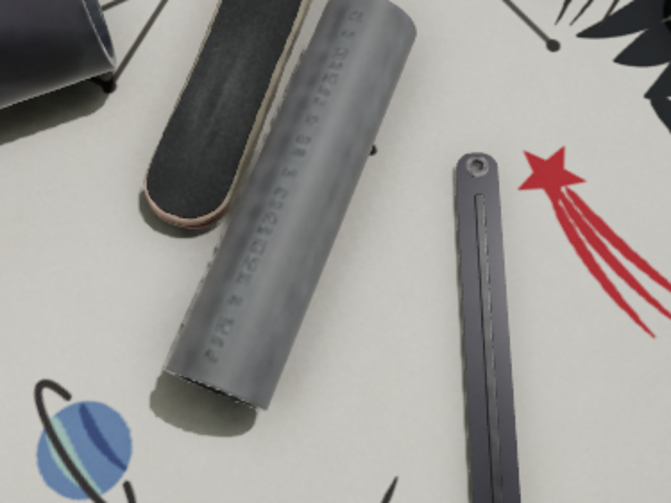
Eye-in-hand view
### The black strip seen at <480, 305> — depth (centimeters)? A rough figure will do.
Depth: 18 centimeters.

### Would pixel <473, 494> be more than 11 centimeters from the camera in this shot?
yep

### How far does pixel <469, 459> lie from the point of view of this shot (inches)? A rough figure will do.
Approximately 7 inches.

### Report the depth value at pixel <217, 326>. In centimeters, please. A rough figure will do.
The depth is 16 centimeters.

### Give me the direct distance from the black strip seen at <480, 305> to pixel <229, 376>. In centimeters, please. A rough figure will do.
It's about 6 centimeters.

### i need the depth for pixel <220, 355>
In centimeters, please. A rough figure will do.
Estimated at 15 centimeters.

